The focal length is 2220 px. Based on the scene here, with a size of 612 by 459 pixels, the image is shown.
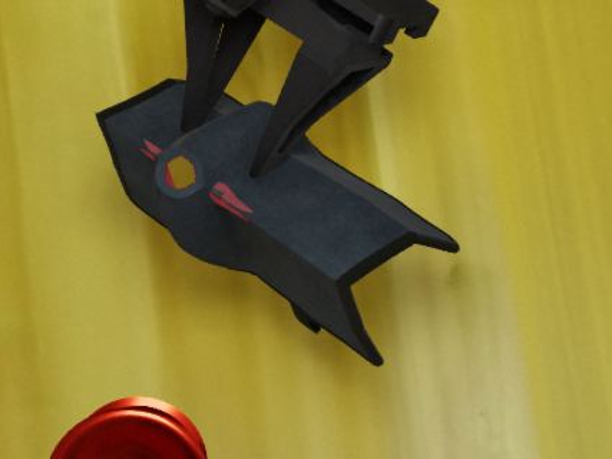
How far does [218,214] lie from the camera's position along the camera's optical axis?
1.001 m

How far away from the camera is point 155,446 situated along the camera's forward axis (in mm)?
952

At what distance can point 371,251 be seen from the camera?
3.216 ft

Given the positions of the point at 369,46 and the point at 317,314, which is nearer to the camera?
the point at 369,46

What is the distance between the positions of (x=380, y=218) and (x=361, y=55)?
8.6cm

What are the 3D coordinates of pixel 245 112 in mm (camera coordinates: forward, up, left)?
(1005, 53, 27)

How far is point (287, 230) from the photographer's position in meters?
0.965

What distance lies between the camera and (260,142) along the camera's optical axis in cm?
97.9

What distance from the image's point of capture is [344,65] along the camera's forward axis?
3.089ft

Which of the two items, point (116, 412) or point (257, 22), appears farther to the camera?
point (257, 22)

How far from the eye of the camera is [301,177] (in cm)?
101.0

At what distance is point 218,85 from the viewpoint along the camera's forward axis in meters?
1.006

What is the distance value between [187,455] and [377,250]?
0.411 feet

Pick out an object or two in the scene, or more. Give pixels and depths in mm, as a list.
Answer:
- dark grey cloth (306,217): 980 mm

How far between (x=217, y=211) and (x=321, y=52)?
100mm

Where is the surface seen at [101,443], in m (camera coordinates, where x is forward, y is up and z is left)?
(0.951, -0.092, 0.088)

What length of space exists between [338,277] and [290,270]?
0.159 feet
